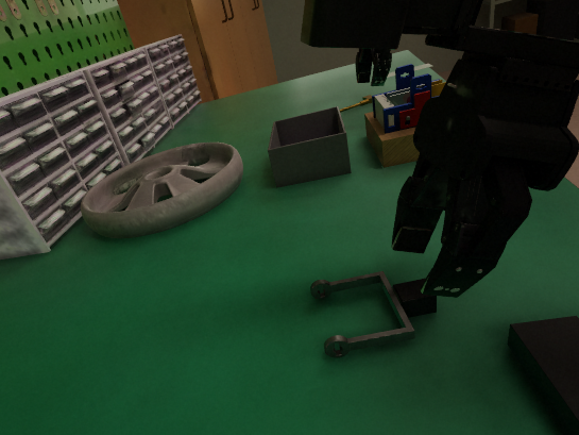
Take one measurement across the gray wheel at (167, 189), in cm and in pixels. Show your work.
Real size: about 26.9 cm
Opposite edges: (83, 218), (243, 164)
Apparent size = sqrt((243 - 83)^2 + (218 - 164)^2) = 169 px
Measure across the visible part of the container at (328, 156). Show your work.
Real size: about 11.3 cm
Opposite edges: (269, 155), (347, 139)
Apparent size = sqrt((347 - 269)^2 + (155 - 139)^2) = 80 px
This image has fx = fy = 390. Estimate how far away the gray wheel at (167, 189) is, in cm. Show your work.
Depth = focal length * real size / apparent size = 390 * 26.9 / 169 = 62.1 cm
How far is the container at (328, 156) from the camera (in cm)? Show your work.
Depth = focal length * real size / apparent size = 390 * 11.3 / 80 = 55.1 cm
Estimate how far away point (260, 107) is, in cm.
109.4
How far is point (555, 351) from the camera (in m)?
0.241
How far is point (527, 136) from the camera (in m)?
0.214
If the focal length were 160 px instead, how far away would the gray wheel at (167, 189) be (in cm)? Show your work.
Depth = focal length * real size / apparent size = 160 * 26.9 / 169 = 25.5 cm
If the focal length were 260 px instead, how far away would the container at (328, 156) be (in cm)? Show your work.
Depth = focal length * real size / apparent size = 260 * 11.3 / 80 = 36.7 cm
